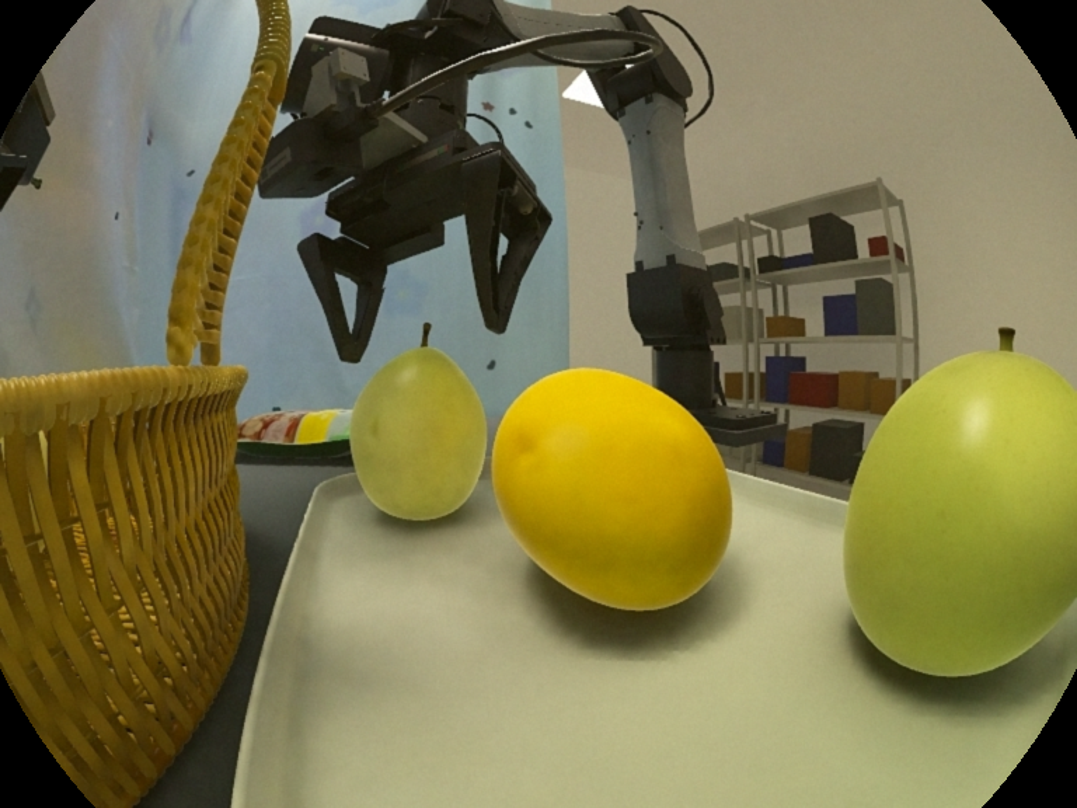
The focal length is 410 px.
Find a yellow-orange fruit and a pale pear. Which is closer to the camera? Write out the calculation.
Yellow-orange fruit: pixel (624, 463), depth ≈ 9.5 cm
Pale pear: pixel (411, 458), depth ≈ 17.0 cm
Compare the depths: 9.5 < 17.0
Closer: yellow-orange fruit
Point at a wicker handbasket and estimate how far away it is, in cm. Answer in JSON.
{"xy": [96, 553], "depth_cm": 3.6}
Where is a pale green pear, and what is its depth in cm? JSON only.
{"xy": [959, 476], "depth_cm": 4.5}
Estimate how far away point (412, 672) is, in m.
0.085
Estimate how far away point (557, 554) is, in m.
0.093
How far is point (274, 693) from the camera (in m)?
0.062
